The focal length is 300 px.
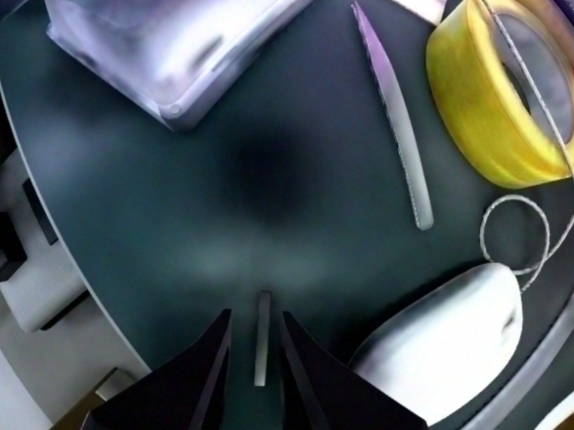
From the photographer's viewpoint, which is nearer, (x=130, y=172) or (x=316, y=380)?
(x=316, y=380)

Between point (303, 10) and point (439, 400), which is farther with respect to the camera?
point (303, 10)

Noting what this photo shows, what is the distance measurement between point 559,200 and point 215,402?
0.238m

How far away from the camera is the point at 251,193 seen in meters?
0.129

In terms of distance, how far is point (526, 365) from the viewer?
0.140 metres

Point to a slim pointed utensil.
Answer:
(396,100)

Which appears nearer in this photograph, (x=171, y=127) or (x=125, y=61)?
(x=125, y=61)

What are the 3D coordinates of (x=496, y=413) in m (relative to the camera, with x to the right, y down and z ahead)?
(0.145, 0.132, 0.137)

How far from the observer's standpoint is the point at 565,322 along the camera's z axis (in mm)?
146

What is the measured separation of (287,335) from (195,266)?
0.054m

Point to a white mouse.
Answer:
(471, 348)

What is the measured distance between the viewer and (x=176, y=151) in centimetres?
12.6

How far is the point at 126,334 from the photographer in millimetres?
120

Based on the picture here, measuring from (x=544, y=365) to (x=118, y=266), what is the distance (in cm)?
28.2

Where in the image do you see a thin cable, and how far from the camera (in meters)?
(515, 52), 0.092 meters

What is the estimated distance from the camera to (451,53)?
0.116 m

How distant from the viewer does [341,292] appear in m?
0.131

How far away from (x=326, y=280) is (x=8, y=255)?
2.574 feet

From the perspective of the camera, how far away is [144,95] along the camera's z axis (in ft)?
0.346

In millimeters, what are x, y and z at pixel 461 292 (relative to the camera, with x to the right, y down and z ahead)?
(79, 34, 116)
